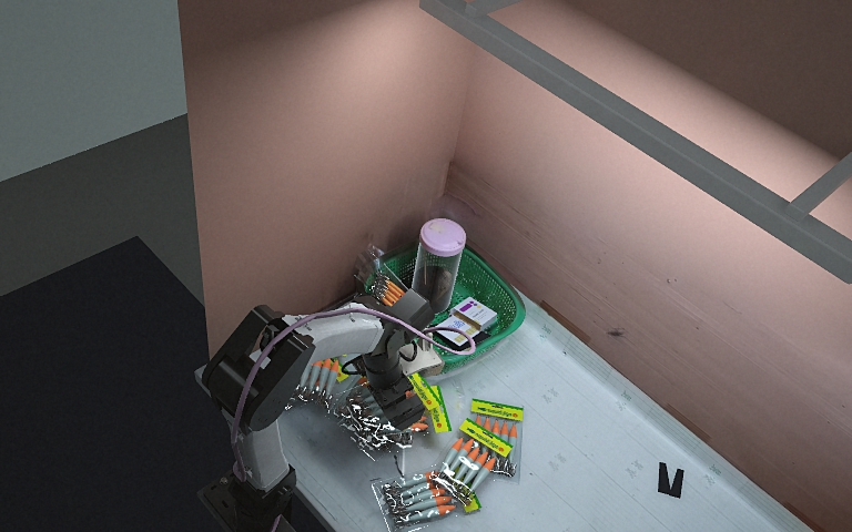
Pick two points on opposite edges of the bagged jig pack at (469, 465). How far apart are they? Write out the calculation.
Real size ≈ 9.9 cm
Endpoints: (442, 448), (491, 480)
Size in the image = √((491 − 442)² + (480 − 448)²) = 59 px
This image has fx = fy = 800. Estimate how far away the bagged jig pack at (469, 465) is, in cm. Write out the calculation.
Distance from the camera = focal length × real size / size in the image = 800 × 9.9 / 59 = 134.2 cm
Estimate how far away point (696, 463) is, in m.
1.471
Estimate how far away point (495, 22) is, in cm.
110.4
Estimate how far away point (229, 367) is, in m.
0.969
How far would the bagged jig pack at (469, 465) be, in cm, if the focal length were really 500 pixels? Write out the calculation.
Distance from the camera = focal length × real size / size in the image = 500 × 9.9 / 59 = 83.9 cm
